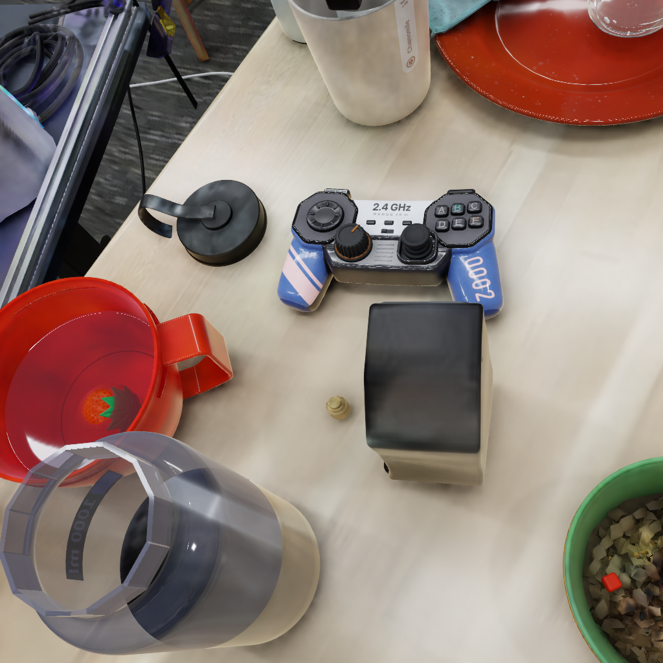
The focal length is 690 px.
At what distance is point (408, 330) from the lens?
0.300 m

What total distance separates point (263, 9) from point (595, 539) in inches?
78.05

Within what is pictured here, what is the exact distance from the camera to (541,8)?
552mm

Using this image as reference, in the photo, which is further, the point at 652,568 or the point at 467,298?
the point at 467,298

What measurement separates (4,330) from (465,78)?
0.379 meters

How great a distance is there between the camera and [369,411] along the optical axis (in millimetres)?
303

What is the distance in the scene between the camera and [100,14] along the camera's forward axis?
0.986 meters

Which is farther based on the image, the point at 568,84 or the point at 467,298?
the point at 568,84

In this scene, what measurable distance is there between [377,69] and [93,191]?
1.594 m

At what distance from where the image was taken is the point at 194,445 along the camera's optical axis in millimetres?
478

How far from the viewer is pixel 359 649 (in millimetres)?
404

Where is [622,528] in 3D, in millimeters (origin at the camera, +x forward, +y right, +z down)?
(364, 155, 104)

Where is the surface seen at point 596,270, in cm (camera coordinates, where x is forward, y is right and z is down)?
(46.1, 17.8, -4.1)

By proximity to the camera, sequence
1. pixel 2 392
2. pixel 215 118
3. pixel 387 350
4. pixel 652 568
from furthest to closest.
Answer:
pixel 215 118, pixel 2 392, pixel 652 568, pixel 387 350

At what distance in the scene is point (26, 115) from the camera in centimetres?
87.3

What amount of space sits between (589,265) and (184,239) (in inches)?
11.64

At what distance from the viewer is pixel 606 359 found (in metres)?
0.437
